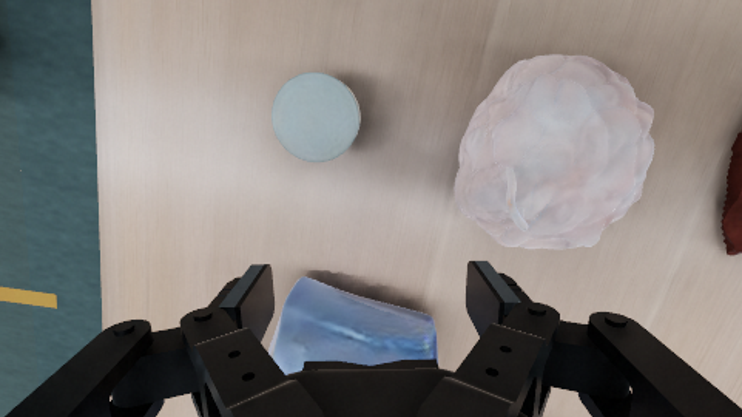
| the bath puff at pixel 546,116 sideways correction | 10 centimetres right. |
| the bath puff at pixel 546,116 forward distance from tips along the gripper's axis | 7 centimetres. |
| gap fingertips point 246,186 | 17 centimetres. |
| Camera frame vertical offset sign from the gripper axis for the bath puff at pixel 546,116 | Up. |
